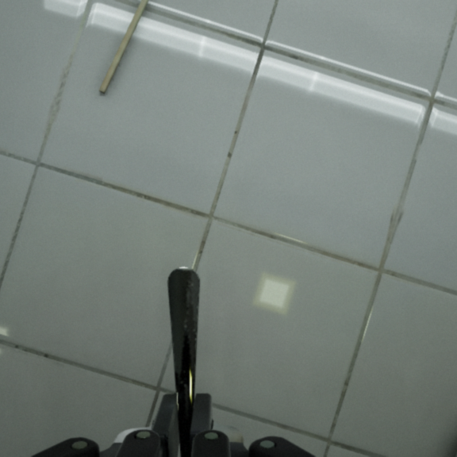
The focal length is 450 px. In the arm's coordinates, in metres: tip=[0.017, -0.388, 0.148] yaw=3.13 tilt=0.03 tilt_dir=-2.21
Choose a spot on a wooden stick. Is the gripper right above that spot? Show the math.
Wooden stick: at (134, 25)
Where the gripper would land: (195, 360)
Error right in the image ~ -0.037 m
Error up in the image ~ 0.206 m
Image right, in the arm's axes = (cos(yaw), sin(yaw)) = (cos(3.13), sin(3.13)) = (-1.000, 0.012)
Image up, in the arm's axes = (-sin(yaw), cos(yaw)) = (-0.012, -1.000)
Move = error right * image right + error up * image up = -0.037 * (-1.000, 0.012) + 0.206 * (-0.012, -1.000) = (0.035, -0.206) m
New position = tip + move = (0.017, -0.388) + (0.035, -0.206) = (0.052, -0.594) m
Length of the move = sqrt(0.035**2 + (-0.206)**2) = 0.209 m
Lined up (within 0.02 m)? 0.209 >= 0.02, so no
